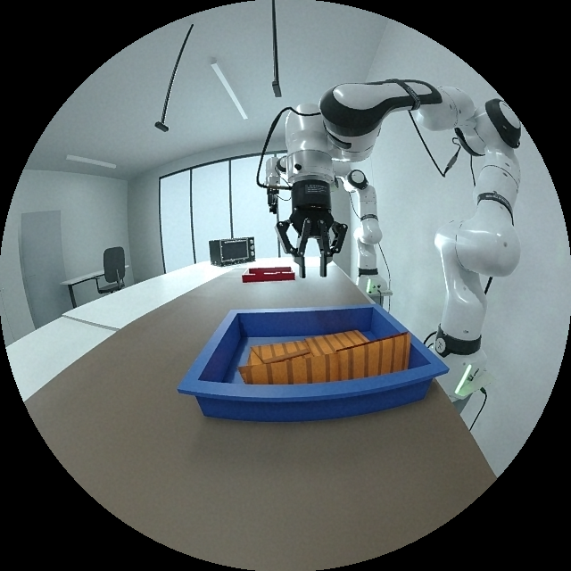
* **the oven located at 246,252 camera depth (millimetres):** 1740
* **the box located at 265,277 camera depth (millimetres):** 1028
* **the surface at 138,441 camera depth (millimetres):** 157
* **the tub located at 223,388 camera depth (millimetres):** 209
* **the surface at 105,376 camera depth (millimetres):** 264
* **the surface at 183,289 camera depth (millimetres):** 941
